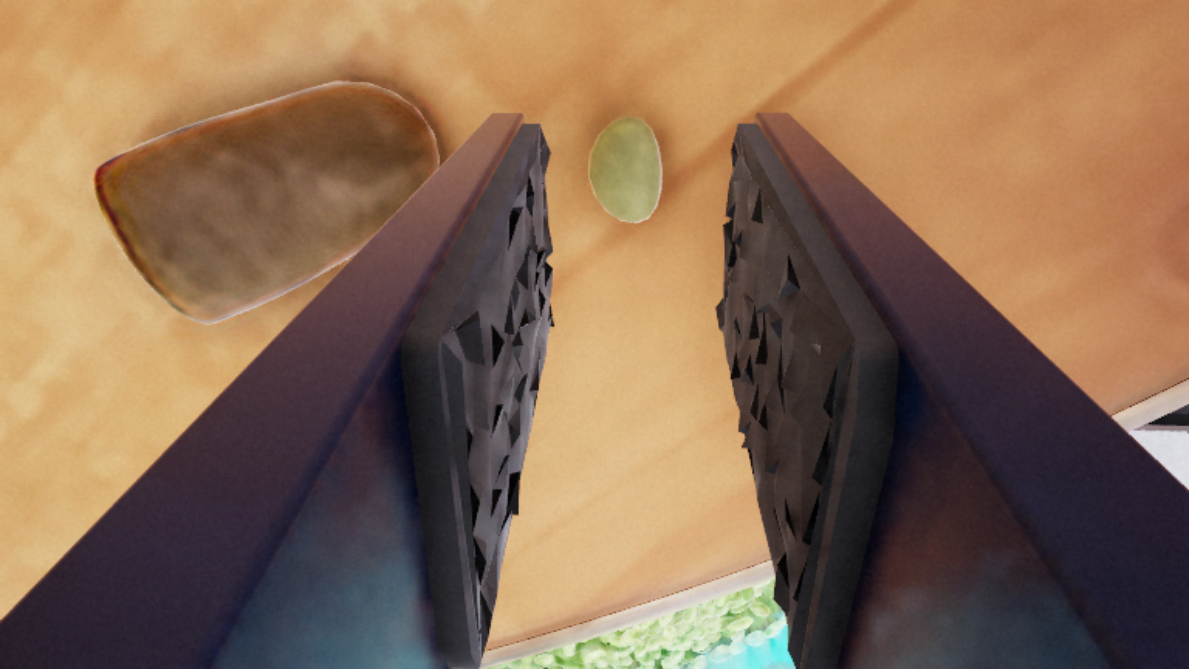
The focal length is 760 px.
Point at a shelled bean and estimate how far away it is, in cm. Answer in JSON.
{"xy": [621, 163], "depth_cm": 9.6}
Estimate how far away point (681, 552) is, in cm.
13.6
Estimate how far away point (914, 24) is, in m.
0.094
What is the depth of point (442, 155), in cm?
10.4
